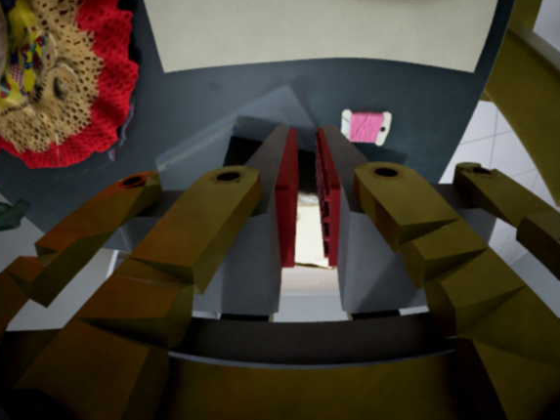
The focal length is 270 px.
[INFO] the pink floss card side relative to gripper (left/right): right
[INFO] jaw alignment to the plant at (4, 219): left: 29 cm, down: 6 cm
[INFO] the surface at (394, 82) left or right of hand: right
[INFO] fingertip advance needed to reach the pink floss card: 12 cm
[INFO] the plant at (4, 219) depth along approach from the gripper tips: 2 cm
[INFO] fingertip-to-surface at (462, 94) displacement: right: 13 cm, up: 2 cm, forward: 11 cm
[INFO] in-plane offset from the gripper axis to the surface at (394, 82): right: 7 cm, up: 3 cm
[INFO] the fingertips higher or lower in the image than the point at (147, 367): higher
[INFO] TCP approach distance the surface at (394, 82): 11 cm
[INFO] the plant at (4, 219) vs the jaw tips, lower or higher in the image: lower
